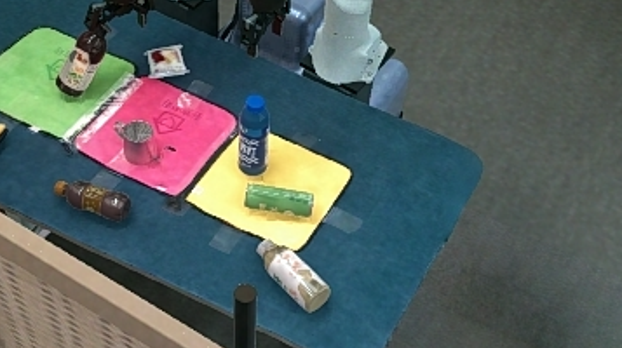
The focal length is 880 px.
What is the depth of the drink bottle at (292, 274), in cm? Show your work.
Actual size ≈ 16.6 cm
Edges: (266, 249), (322, 304)
Size in pixels = √((322 − 266)² + (304 − 249)²) = 78 px
Depth = focal length × actual size / size in pixels = 880 × 16.6 / 78 = 187.3 cm
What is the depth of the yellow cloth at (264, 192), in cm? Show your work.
Actual size ≈ 35.3 cm
Edges: (188, 194), (344, 190)
Size in pixels = √((344 − 188)² + (194 − 190)²) = 156 px
Depth = focal length × actual size / size in pixels = 880 × 35.3 / 156 = 199.1 cm
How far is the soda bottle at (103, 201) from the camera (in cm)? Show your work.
Actual size ≈ 14.0 cm
Edges: (63, 188), (128, 210)
Size in pixels = √((128 − 63)² + (210 − 188)²) = 69 px
Depth = focal length × actual size / size in pixels = 880 × 14.0 / 69 = 178.6 cm
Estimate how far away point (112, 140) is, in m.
2.003
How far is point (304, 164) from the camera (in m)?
2.053
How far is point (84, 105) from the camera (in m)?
2.049
